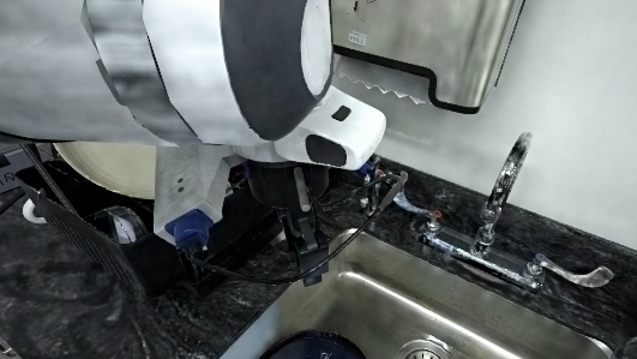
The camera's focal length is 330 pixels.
Q1. Estimate the true distance between the spot at pixel (70, 223) and the faucet handle at (588, 281). Reply in plain English.
A1. The spot at pixel (70, 223) and the faucet handle at (588, 281) sit about 79 cm from each other.

Q2. Let me know the depth of the faucet handle at (588, 281). Reply in plain English.
A2. The distance from the camera to the faucet handle at (588, 281) is 46 cm.

Q3. What is the distance between the camera and the spot at pixel (70, 223)? Reply in plain English.
A3. The spot at pixel (70, 223) appears at a camera distance of 52 cm.

Q4. whats closer to the camera the spot at pixel (396, 209) or the spot at pixel (516, 318)
Reply in plain English.
A4. Out of the spot at pixel (396, 209) and the spot at pixel (516, 318), closest to the camera is the spot at pixel (516, 318).

Q5. Which is the more faraway one, the spot at pixel (563, 155) or the spot at pixel (67, 25)? Reply in plain English.
A5. In this photo, of the spot at pixel (563, 155) and the spot at pixel (67, 25), the more distant one is the spot at pixel (563, 155).

Q6. Could you estimate how far the spot at pixel (484, 336) is from the camera? Reply in plain English.
A6. Along the camera's viewing axis, the spot at pixel (484, 336) is 60 cm out.

Q7. Where along the depth axis is the spot at pixel (5, 46), counting from the camera? Reply in plain English.
A7. The range from the camera to the spot at pixel (5, 46) is 14 cm.

Q8. How far is the spot at pixel (563, 155) to the spot at pixel (396, 209)? Reply in plain English.
A8. The spot at pixel (563, 155) and the spot at pixel (396, 209) sit about 35 cm from each other.

